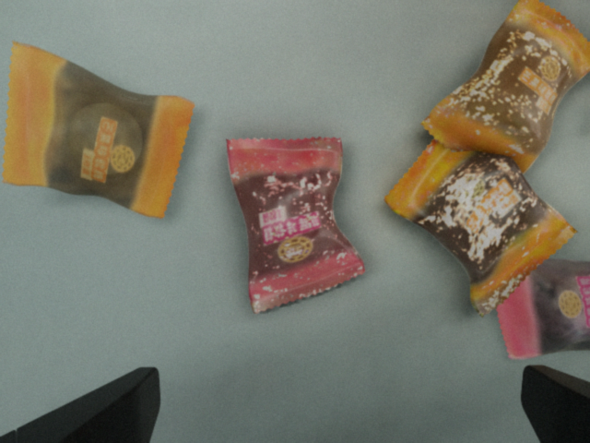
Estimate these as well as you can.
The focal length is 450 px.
How far is the pink candy packet at [289, 231] laterally from where the fingertips are in millimeters? Just the number. Count right as positive. -13
Required end-effector translation to the orange snack packet at [515, 93] in millimeters? Just the number. Count right and down and forward as positive. [+77, -76, +87]
Sideways distance, fingertips to the point at [359, 120] in millimeters? Just the number. Positive means right. +19
Say whether the point at [193, 42] is less than 300 millimeters from the pincer tips. yes
How far does the hand have to reach forward to get level with the pink candy packet at [289, 231] in millimeters? Just the number. 77
